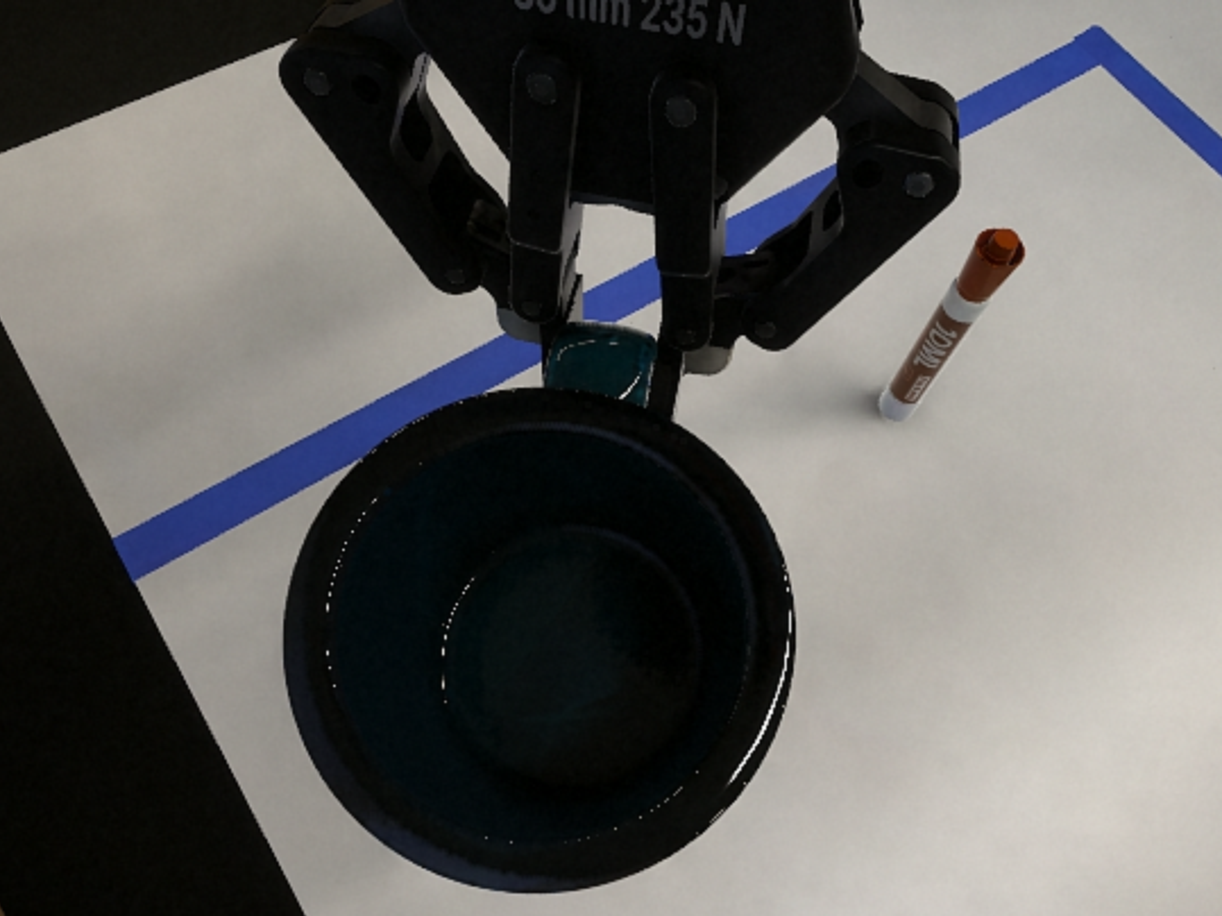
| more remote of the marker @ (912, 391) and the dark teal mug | the marker |
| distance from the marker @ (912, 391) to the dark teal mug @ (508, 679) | 24.1 centimetres |
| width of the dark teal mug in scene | 10.2 centimetres |
